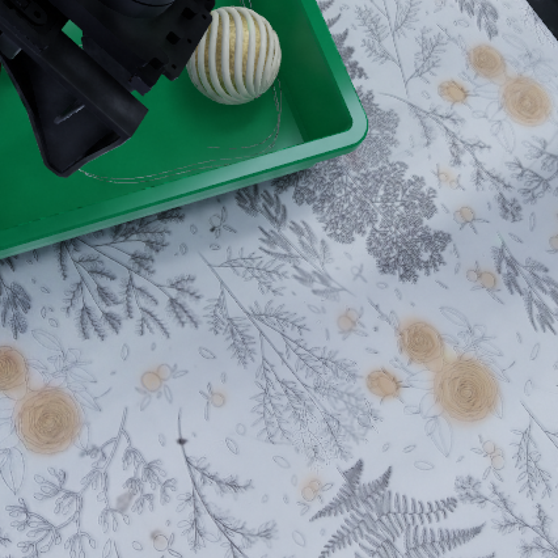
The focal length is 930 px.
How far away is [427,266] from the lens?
2.073 feet

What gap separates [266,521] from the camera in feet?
1.844

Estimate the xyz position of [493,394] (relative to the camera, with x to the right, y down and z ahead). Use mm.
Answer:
(138, 75, 617)

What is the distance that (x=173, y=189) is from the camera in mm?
538

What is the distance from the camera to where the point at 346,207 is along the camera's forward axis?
2.068 feet

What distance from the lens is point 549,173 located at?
2.209ft

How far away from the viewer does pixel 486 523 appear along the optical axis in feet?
1.946

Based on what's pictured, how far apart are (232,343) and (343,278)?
0.088 metres

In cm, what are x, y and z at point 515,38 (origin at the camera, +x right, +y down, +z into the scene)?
(17.6, -18.0, 69.9)

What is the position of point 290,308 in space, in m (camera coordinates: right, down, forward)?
(0.007, 0.019, 0.602)

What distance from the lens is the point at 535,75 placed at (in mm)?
694

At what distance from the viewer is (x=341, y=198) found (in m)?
0.631

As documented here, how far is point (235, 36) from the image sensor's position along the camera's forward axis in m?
0.576
